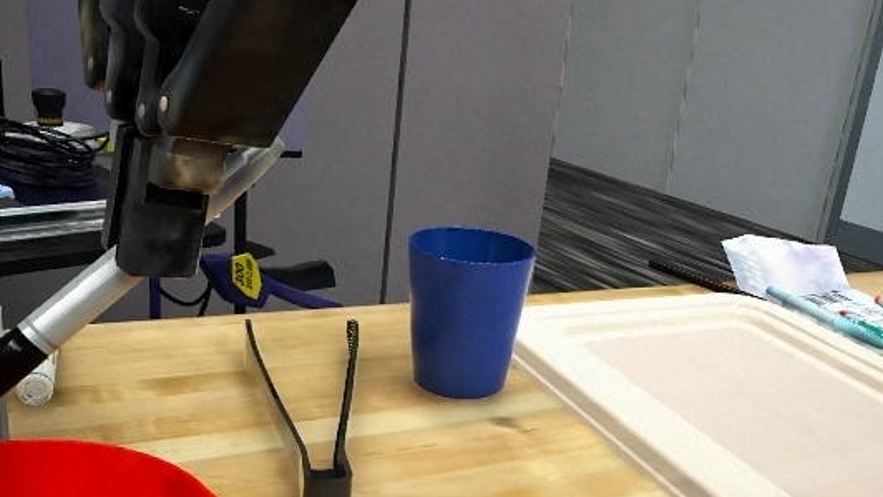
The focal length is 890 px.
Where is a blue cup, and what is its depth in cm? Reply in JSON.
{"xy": [483, 301], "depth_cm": 53.8}
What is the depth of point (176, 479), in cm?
30.5
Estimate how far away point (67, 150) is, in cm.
107.3
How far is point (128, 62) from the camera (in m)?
0.240
